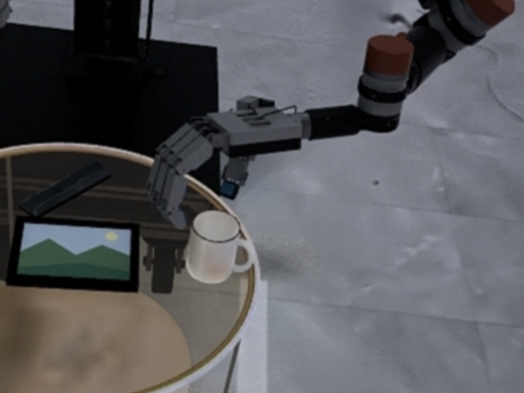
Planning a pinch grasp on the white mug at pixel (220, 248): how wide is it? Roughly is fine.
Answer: approximately 0.1 m
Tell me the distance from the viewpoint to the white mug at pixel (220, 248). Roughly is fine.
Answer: approximately 1.4 m
